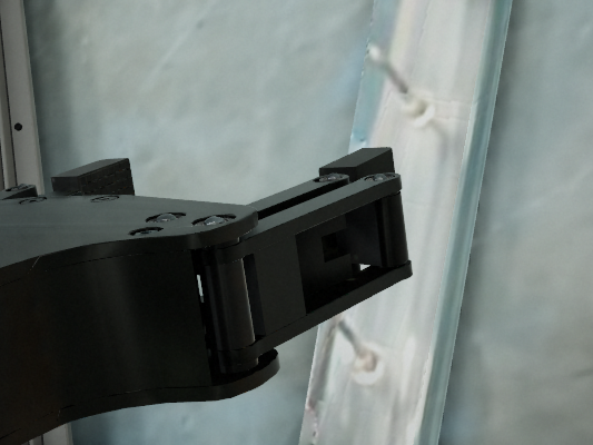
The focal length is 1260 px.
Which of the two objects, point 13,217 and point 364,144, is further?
point 364,144

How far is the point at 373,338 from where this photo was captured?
0.981ft

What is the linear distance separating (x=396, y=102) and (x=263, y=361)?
0.462 ft

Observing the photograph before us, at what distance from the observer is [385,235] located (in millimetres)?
213

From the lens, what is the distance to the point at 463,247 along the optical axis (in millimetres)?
301

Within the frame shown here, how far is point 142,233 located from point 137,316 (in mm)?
12

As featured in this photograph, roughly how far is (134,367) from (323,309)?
3.3 centimetres

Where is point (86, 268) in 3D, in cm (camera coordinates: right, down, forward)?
(-3.0, 0.7, 17.7)

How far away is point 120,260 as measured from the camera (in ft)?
0.583

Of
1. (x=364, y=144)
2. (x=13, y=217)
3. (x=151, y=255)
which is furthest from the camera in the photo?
(x=364, y=144)

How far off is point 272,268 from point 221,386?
0.065 feet

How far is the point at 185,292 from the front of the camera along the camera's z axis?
17.7 cm

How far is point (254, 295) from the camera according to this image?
186mm

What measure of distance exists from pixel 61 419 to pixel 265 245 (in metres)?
0.039

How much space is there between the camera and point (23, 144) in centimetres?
38.0

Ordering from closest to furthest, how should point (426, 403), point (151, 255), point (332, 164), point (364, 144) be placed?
point (151, 255)
point (332, 164)
point (426, 403)
point (364, 144)

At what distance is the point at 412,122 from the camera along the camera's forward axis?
31.1 cm

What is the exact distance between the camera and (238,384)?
0.181 metres

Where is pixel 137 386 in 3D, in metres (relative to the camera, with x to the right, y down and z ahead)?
(-0.023, 0.024, 0.182)

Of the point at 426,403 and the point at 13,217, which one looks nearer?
the point at 13,217

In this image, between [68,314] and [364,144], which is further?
[364,144]

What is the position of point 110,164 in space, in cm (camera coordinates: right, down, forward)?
(-4.0, -1.3, 27.1)

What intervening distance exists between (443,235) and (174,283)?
0.130 meters
